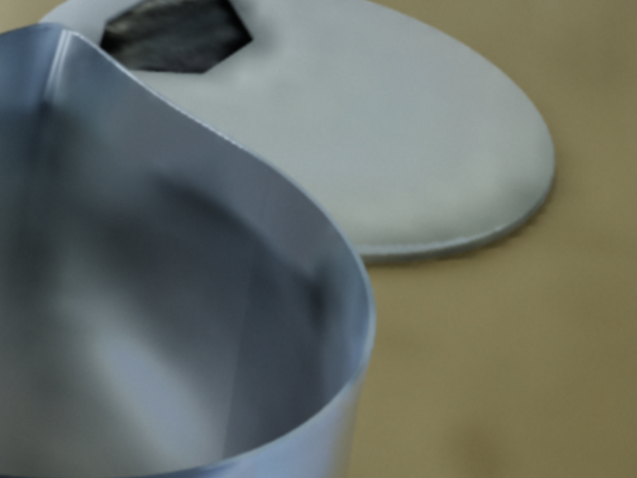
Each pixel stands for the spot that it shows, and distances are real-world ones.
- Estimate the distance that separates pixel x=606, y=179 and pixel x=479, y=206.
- 0.031 metres
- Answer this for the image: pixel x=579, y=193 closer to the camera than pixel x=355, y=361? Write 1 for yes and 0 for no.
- 0
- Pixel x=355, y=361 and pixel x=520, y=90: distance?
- 0.224 metres
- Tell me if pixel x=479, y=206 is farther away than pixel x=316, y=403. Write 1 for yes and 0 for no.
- 1
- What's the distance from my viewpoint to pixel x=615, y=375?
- 0.391 metres
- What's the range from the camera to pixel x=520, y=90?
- 0.459 metres
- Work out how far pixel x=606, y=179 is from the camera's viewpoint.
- 0.443 metres
